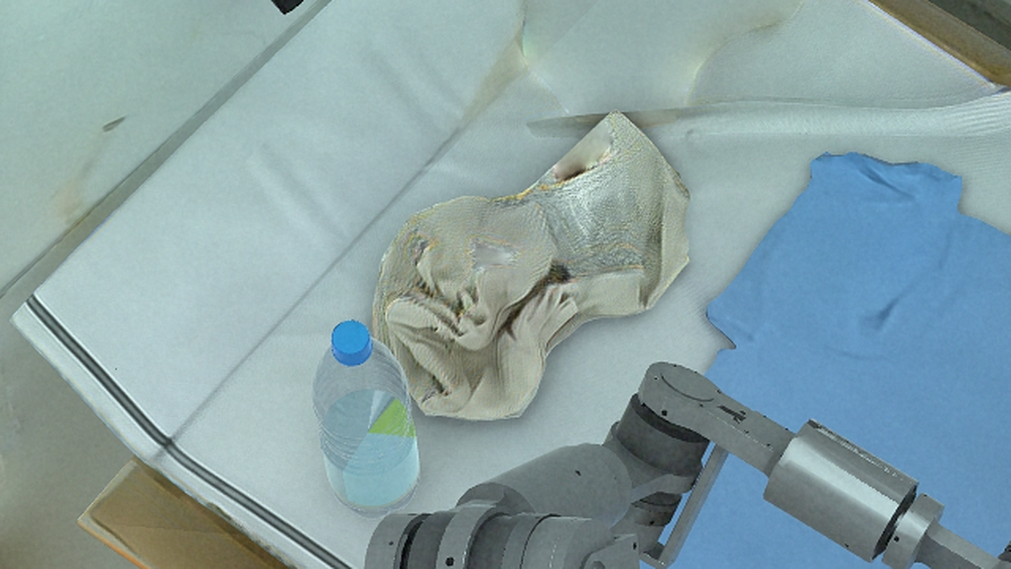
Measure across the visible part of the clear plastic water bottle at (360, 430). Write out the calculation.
Real size: about 8.0 cm
Opposite edges: (320, 438), (412, 420)
Size in pixels = sqrt((412 - 320)^2 + (438 - 420)^2) = 94 px
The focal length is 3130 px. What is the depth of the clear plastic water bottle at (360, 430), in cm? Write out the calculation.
Distance = focal length * real size / size in pixels = 3130 * 8.0 / 94 = 266.4 cm
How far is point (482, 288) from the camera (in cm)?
274.0
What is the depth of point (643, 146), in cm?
287.3
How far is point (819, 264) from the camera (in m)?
2.834
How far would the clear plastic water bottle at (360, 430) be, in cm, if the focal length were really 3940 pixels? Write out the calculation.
Distance = focal length * real size / size in pixels = 3940 * 8.0 / 94 = 335.3 cm
